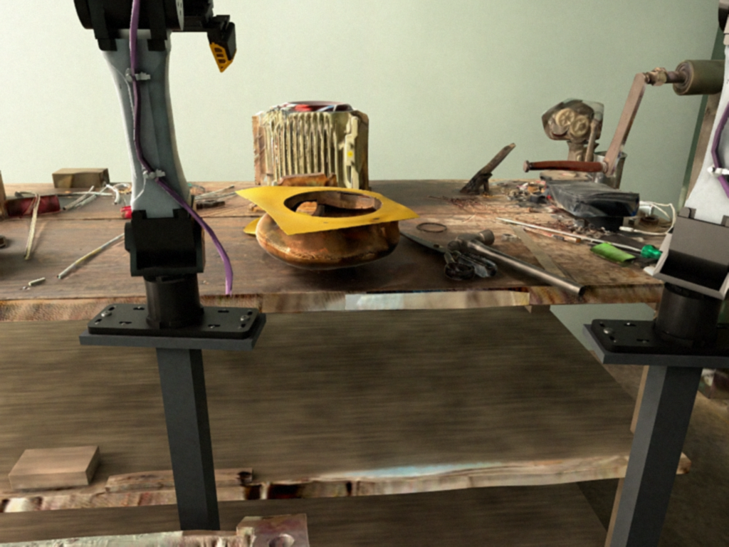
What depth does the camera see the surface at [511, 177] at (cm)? roughly 236.5 centimetres
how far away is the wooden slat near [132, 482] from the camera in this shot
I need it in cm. roughly 99.6 centimetres
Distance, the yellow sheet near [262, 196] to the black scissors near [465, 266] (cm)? roughly 34.9 centimetres
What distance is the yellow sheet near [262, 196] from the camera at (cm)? roughly 93.6 centimetres
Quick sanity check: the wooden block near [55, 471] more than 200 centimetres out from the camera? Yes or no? no
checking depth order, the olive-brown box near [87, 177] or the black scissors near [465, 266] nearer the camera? the black scissors
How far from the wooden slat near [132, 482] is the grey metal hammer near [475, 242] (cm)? roughly 73.0 centimetres
